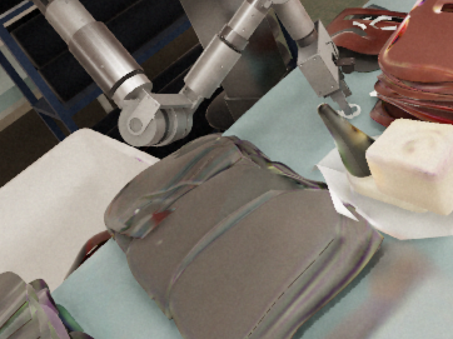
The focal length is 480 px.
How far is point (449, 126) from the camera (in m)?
0.703
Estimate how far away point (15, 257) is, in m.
1.622
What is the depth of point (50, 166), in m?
1.661
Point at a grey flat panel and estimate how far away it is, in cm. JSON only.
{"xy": [203, 244], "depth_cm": 84.0}
